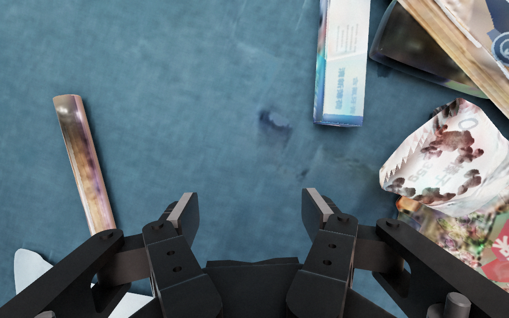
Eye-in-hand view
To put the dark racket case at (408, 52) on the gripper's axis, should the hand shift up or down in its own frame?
Shift up.

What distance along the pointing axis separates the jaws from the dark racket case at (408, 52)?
Approx. 11 centimeters.

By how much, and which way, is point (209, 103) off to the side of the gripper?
Roughly 4 centimeters left for point (209, 103).

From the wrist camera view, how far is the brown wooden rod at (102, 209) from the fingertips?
Around 19 centimeters to the brown wooden rod.

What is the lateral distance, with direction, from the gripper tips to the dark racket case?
Around 15 centimeters right.

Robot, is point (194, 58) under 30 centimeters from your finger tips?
Yes.

